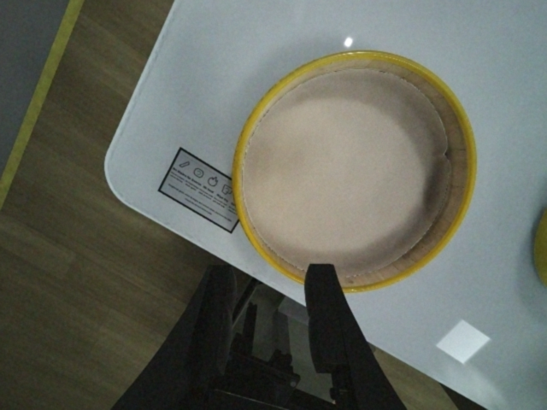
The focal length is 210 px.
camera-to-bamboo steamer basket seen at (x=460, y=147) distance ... 19 cm
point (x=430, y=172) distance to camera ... 22 cm
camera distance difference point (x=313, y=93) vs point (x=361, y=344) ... 12 cm
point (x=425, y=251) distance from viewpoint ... 20 cm
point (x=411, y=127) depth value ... 21 cm
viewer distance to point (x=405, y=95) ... 20 cm
